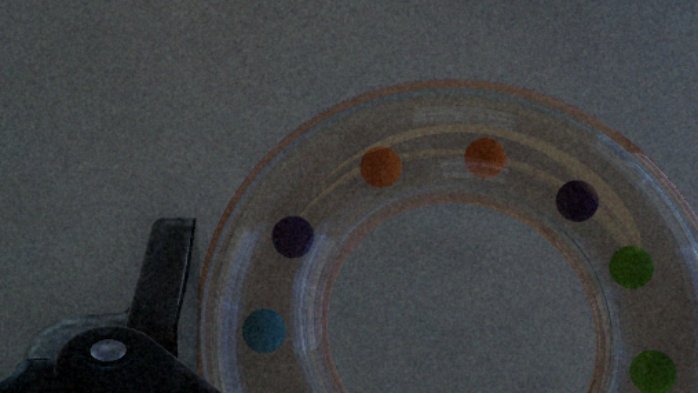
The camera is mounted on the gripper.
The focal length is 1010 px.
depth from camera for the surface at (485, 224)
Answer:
About 199 millimeters
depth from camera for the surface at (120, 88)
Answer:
About 205 millimeters
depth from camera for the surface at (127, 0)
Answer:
About 214 millimeters
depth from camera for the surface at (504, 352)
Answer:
About 188 millimeters
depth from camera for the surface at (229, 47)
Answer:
About 211 millimeters
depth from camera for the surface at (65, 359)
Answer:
About 112 millimeters
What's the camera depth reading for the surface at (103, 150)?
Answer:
About 199 millimeters
